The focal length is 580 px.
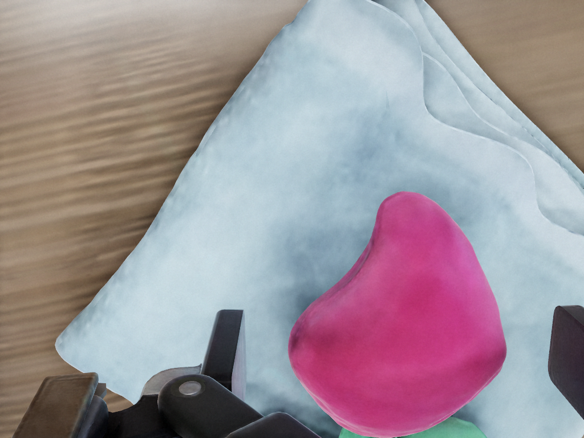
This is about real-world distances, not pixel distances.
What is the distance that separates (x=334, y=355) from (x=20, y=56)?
14.4 cm

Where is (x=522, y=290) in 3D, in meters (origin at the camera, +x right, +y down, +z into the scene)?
(0.078, 0.024, 0.199)

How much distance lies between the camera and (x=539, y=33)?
0.642 ft

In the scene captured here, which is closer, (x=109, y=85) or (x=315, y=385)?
(x=315, y=385)

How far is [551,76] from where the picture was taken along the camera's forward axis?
199 mm

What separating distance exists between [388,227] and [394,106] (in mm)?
41

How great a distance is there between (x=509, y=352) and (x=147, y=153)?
14.4 centimetres

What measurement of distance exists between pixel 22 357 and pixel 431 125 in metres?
0.175

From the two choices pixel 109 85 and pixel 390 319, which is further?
pixel 109 85

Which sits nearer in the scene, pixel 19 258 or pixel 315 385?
pixel 315 385

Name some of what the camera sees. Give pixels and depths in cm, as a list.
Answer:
- beetroot plushie (435,345): 15.2 cm

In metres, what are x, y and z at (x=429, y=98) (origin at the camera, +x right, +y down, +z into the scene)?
(0.043, -0.037, 0.181)

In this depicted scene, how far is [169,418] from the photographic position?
108mm

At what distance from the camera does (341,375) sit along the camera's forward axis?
156mm

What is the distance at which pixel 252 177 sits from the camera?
17.8 centimetres

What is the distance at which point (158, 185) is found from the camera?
0.686 feet

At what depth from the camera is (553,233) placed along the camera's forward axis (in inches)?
7.64

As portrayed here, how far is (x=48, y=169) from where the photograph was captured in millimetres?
208
